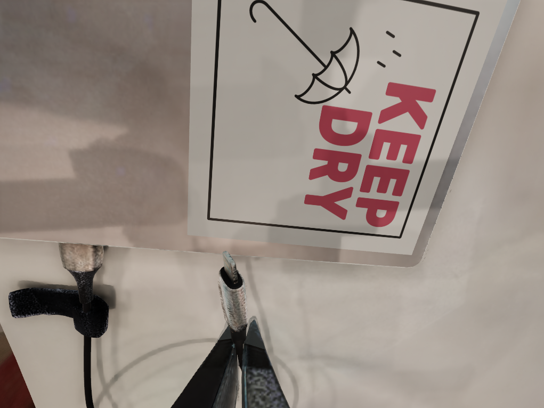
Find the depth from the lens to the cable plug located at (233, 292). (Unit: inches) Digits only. 2.7
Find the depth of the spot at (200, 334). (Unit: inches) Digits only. 5.6
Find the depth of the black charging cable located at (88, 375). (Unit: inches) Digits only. 5.1
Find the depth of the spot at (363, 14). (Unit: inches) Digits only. 2.9
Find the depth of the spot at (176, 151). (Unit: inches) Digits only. 3.3
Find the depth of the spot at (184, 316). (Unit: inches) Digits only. 5.4
